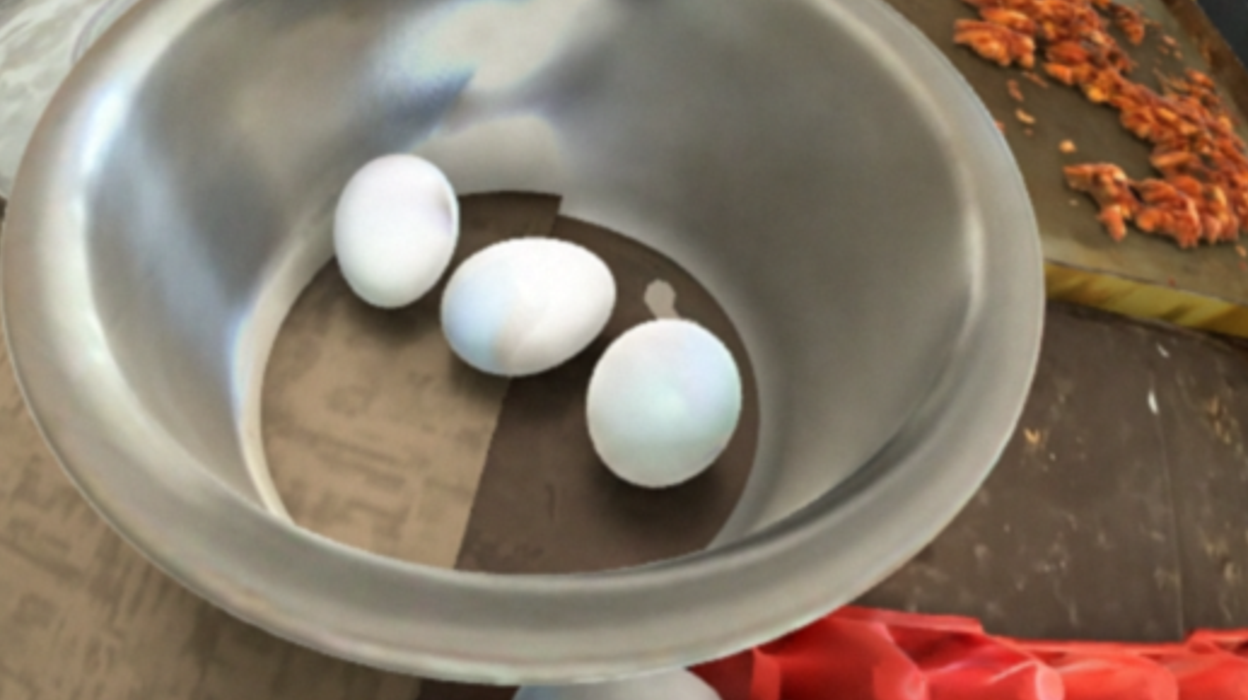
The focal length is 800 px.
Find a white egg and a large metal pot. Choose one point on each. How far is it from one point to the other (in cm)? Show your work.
White egg: at (399, 237), depth ≈ 25.7 cm
Large metal pot: at (189, 182), depth ≈ 21.1 cm
Gap in the image plane ≈ 5.6 cm
Depth gap = 25.7 - 21.1 = 4.6 cm
Total distance = sqrt(gap in the image plane^2 + depth gap^2) = sqrt(5.6^2 + 4.6^2) = 7.2 cm
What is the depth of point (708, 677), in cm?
19.8
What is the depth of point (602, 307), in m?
0.26
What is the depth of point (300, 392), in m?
0.26
